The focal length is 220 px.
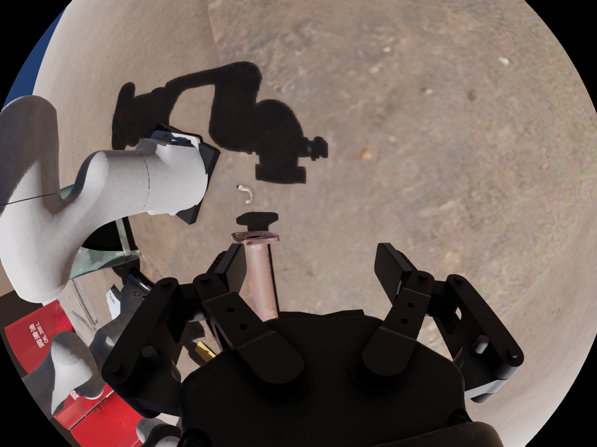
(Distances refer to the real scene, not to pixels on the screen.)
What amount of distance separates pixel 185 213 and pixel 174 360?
426mm

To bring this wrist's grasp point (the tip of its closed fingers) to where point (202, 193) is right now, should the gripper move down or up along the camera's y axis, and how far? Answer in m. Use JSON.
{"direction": "up", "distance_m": 0.080}

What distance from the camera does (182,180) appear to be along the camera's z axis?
354mm

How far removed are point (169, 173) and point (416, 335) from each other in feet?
1.278

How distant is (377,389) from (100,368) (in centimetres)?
67.1

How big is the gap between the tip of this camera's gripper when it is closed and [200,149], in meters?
0.369

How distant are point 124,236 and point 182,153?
0.370 m

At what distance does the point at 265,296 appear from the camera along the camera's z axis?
0.370 m

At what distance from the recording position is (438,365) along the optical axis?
4.5 cm

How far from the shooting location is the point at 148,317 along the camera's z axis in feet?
0.204

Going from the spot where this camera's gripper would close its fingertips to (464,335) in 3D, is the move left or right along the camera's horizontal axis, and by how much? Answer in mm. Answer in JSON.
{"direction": "right", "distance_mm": 59}

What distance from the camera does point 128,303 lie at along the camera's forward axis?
474 mm

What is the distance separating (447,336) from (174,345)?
0.390 ft

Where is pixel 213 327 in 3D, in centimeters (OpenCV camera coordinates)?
(-3.2, 3.9, 7.2)

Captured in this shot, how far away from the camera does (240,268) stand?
121mm

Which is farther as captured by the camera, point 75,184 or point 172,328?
point 75,184

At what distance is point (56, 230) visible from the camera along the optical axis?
0.136 m

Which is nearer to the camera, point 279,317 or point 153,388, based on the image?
point 153,388

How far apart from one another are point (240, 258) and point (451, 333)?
0.119 metres

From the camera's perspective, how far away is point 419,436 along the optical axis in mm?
16

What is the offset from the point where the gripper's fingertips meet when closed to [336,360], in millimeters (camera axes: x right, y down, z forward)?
(2, 20, -87)

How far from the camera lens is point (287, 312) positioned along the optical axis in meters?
0.075

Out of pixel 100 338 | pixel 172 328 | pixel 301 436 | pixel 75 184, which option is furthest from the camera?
pixel 100 338

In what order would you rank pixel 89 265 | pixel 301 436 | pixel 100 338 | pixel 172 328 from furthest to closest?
pixel 89 265
pixel 100 338
pixel 172 328
pixel 301 436

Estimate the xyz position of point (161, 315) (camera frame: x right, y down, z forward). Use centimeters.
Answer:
(-5.1, 3.4, 6.5)

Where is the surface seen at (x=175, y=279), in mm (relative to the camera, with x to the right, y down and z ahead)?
(-56, 26, 87)

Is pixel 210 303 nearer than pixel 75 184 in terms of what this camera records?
Yes
